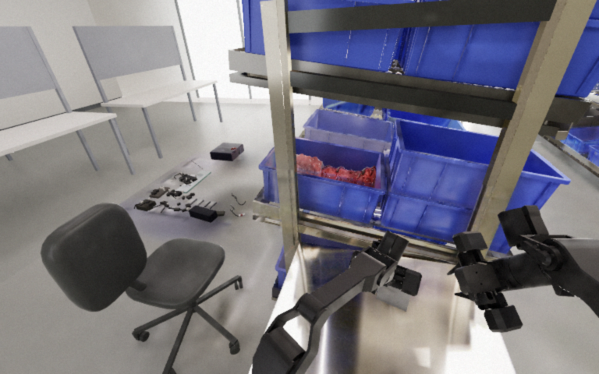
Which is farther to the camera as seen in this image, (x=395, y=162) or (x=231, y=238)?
(x=231, y=238)

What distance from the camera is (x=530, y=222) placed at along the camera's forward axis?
0.448m

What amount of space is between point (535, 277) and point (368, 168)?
667mm

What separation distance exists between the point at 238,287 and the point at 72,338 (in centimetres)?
97.0

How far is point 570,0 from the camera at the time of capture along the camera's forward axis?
546mm

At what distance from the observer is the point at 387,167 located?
1.117m

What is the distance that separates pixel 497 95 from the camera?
2.271 ft

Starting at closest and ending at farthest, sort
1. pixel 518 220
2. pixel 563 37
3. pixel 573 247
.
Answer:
pixel 573 247, pixel 518 220, pixel 563 37

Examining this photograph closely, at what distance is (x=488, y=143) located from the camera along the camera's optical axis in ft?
3.575

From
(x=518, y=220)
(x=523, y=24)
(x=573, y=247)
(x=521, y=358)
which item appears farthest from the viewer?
(x=521, y=358)

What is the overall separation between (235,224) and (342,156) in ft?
4.808

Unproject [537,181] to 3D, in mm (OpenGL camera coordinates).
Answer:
(734, 16, -810)

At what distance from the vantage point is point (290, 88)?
2.599 feet

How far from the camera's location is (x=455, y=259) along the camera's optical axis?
3.163 feet

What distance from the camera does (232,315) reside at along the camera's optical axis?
1.631 m

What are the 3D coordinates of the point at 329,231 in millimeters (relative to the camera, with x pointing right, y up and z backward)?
(118, -173, -1033)

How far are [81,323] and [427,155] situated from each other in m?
2.142

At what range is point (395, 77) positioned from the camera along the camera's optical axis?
73.5cm

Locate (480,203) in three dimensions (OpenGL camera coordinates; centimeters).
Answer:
(56.3, -5.2, -82.0)

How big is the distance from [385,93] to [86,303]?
4.169 feet

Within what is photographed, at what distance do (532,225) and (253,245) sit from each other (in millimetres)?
1922

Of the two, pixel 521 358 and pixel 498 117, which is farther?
pixel 521 358
